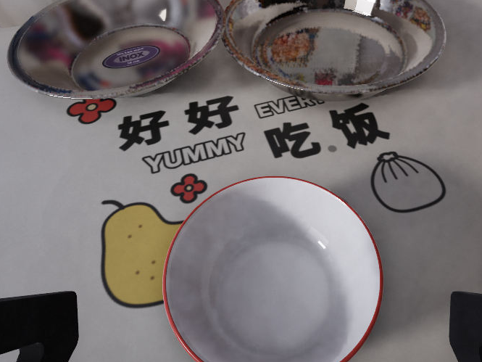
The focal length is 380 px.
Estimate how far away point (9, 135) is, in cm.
24.3
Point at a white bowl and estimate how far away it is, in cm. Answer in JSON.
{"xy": [298, 273], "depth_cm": 17.6}
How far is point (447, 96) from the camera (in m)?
0.26
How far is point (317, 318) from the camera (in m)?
0.16
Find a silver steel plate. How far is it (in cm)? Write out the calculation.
Position in the image: (49, 51)
Endpoints: (6, 58), (226, 21)
Size in pixels = sqrt((226 - 6)**2 + (58 - 21)**2) = 223 px
True size ~ 14.8 cm
Depth = focal length * true size / size in pixels = 380 * 14.8 / 223 = 25.2 cm
